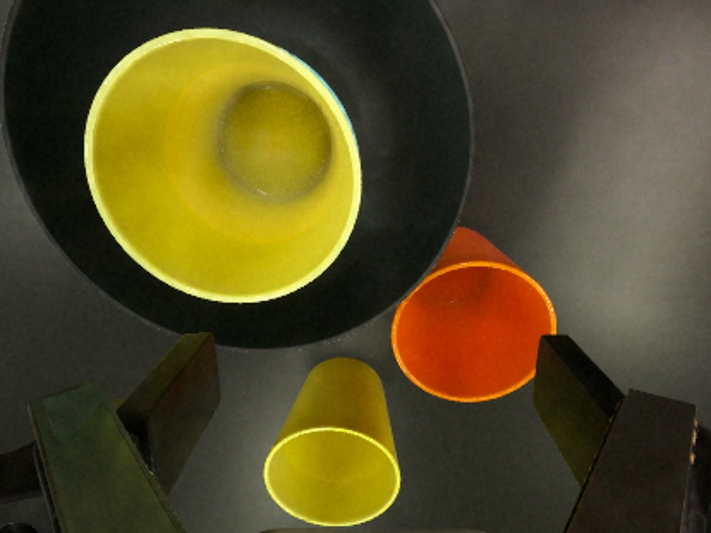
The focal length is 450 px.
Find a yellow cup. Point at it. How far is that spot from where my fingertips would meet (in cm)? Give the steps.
Where the fingertips would meet: pixel (376, 343), depth ≈ 13.4 cm
Yellow cup: pixel (358, 471), depth ≈ 29.8 cm
Forward = object depth - fingertip depth = 29.8 - 13.4 = 16.4 cm
Right of the fingertips ≈ -1.1 cm
Down from the fingertips ≈ 10.9 cm
Total distance = sqrt(forward^2 + right^2 + down^2) = sqrt(16.4^2 + (-1.1)^2 + 10.9^2) = 19.7 cm
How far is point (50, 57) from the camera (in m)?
0.167
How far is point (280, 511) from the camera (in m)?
0.391
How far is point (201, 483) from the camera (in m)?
0.379
